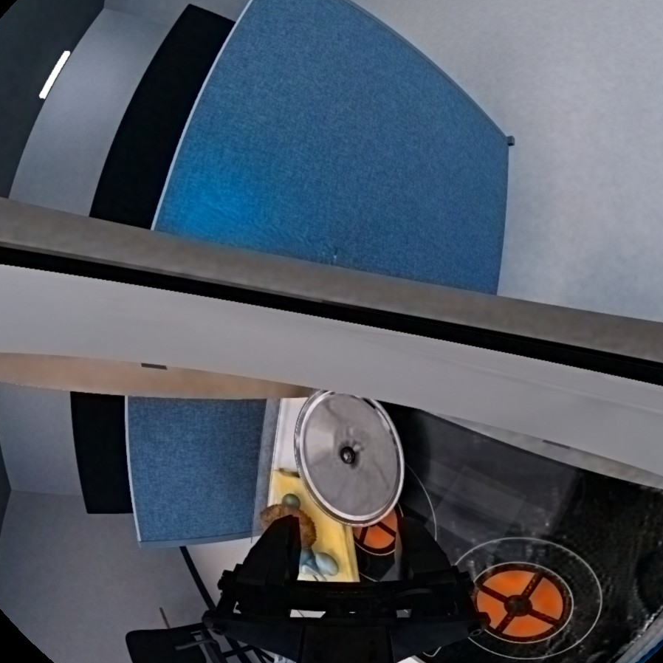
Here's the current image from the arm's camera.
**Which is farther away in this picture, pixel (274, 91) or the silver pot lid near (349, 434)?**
pixel (274, 91)

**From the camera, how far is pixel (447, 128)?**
56.8 cm

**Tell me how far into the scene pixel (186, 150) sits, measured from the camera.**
31.9 cm

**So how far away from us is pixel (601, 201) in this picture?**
53.4 cm

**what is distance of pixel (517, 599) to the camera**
9.9 cm

